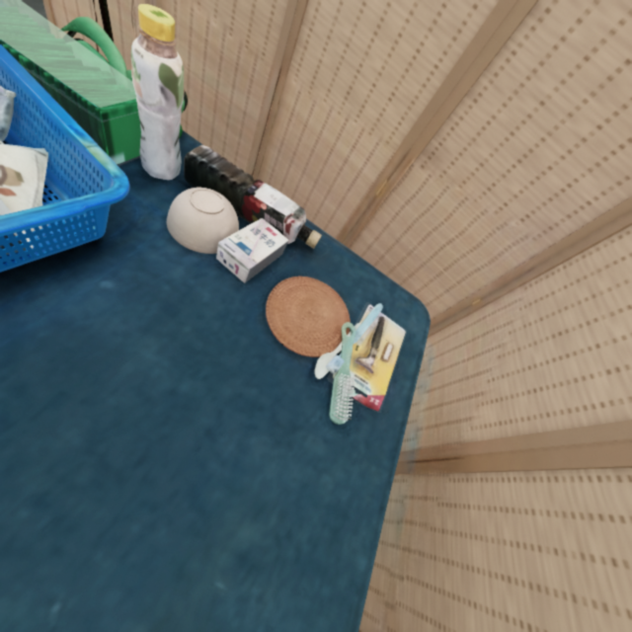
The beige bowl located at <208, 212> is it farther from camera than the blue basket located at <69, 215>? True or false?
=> True
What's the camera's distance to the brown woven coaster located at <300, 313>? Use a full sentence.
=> In camera coordinates, the brown woven coaster located at <300, 313> has a depth of 47.6 centimetres.
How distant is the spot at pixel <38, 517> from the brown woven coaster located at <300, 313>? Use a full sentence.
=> The Euclidean distance from the brown woven coaster located at <300, 313> to the spot at pixel <38, 517> measures 36.9 centimetres.
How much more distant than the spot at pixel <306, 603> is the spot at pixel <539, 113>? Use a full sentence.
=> Seen from the camera, the spot at pixel <539, 113> lies further off than the spot at pixel <306, 603> by about 35.4 centimetres.
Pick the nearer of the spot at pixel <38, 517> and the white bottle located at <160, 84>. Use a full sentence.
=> Of the spot at pixel <38, 517> and the white bottle located at <160, 84>, nearest the camera position is the spot at pixel <38, 517>.
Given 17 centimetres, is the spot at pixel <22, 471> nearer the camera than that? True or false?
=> False
